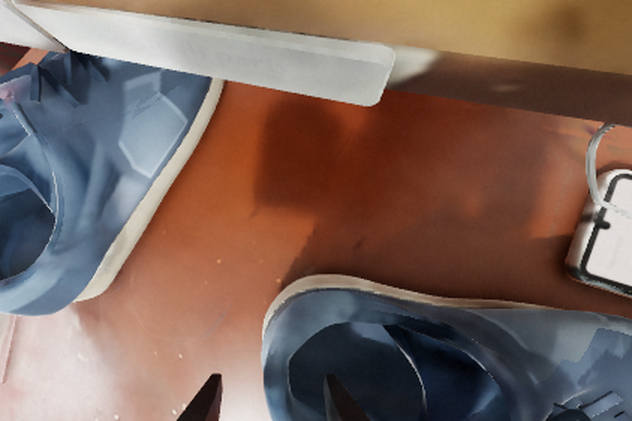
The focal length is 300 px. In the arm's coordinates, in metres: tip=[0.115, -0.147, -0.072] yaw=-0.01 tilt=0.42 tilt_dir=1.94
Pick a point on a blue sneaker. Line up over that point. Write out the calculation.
Blue sneaker: pixel (51, 198)
Where the gripper would land: (280, 360)
Offset right in the image ≈ -0.141 m
Offset up in the image ≈ 0.089 m
Image right, in the arm's axes = (cos(yaw), sin(yaw)) = (cos(-0.01), sin(-0.01)) = (1.000, -0.010)
Image up, in the arm's axes = (-sin(yaw), cos(yaw)) = (0.010, 1.000)
Move = offset right * image right + offset up * image up = -0.141 * (1.000, -0.010) + 0.089 * (0.010, 1.000) = (-0.140, 0.090) m
Goal = tip + move = (0.115, -0.147) + (-0.140, 0.090) = (-0.025, -0.057) m
Length of the move = sqrt((-0.140)^2 + 0.090^2) = 0.166 m
Lined up before the move (within 0.02 m)? 0.166 >= 0.02, so no
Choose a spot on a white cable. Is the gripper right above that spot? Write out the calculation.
White cable: pixel (590, 149)
Where the gripper would land: (280, 360)
Offset right in the image ≈ 0.133 m
Offset up in the image ≈ 0.100 m
Image right, in the arm's axes = (cos(yaw), sin(yaw)) = (cos(-0.01), sin(-0.01)) = (1.000, -0.010)
Image up, in the arm's axes = (-sin(yaw), cos(yaw)) = (0.010, 1.000)
Move = offset right * image right + offset up * image up = 0.133 * (1.000, -0.010) + 0.100 * (0.010, 1.000) = (0.134, 0.099) m
Goal = tip + move = (0.115, -0.147) + (0.134, 0.099) = (0.249, -0.048) m
Length of the move = sqrt(0.134^2 + 0.099^2) = 0.167 m
Lined up (within 0.02 m)? 0.167 >= 0.02, so no
